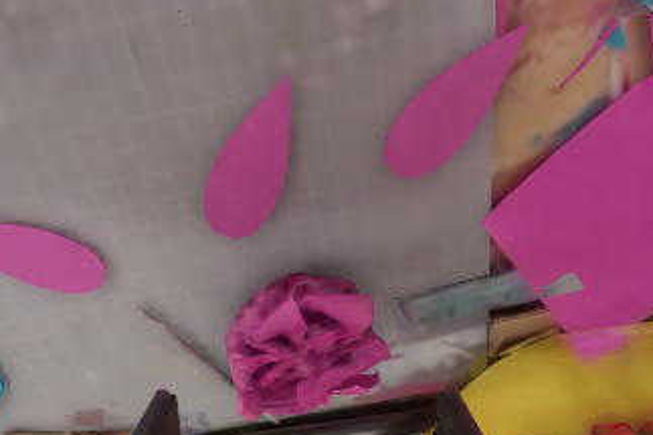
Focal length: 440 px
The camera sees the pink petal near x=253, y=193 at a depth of 16 cm.
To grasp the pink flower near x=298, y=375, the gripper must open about 6 cm.
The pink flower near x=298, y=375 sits 17 cm from the camera.
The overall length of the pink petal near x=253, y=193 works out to 6 cm.
